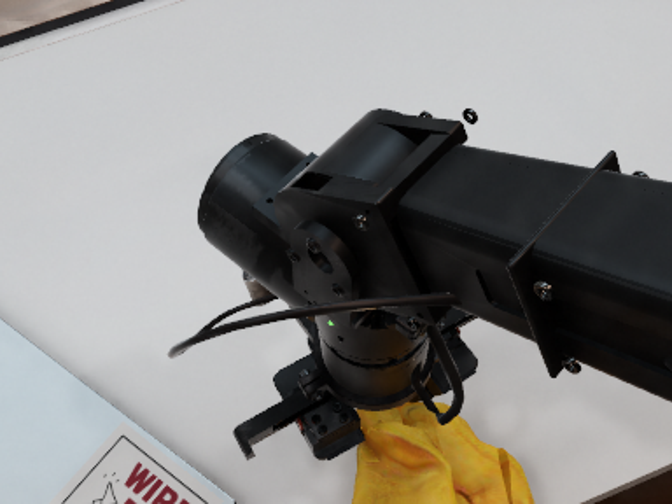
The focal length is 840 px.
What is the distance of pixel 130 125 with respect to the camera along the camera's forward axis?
720mm

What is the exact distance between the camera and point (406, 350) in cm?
39.4

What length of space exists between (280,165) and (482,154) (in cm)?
12.8

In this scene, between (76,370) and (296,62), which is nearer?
(76,370)

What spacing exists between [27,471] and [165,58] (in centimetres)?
38.2

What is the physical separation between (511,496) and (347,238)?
0.856 feet

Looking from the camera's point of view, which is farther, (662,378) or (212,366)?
(212,366)

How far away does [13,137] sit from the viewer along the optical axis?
28.41 inches

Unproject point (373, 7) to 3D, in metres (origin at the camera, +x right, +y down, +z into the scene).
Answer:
(0.035, -0.224, 0.771)

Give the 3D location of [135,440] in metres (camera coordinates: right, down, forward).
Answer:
(-0.132, 0.124, 0.556)

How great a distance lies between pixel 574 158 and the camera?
67.3 centimetres

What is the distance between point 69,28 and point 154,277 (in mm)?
288

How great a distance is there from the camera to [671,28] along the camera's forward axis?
73.5 cm

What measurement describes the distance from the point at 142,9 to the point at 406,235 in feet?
1.937

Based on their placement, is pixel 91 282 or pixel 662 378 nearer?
pixel 662 378

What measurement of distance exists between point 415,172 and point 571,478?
0.342 metres

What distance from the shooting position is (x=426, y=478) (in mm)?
495

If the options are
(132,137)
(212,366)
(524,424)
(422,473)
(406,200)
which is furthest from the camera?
(132,137)

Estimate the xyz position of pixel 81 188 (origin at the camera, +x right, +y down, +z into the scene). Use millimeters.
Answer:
(-209, -52, 690)

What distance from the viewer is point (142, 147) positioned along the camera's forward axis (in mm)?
707

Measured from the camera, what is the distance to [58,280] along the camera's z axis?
0.647 metres

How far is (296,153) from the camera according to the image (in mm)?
395

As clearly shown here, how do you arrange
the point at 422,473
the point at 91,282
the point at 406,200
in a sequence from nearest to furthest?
the point at 406,200 → the point at 422,473 → the point at 91,282
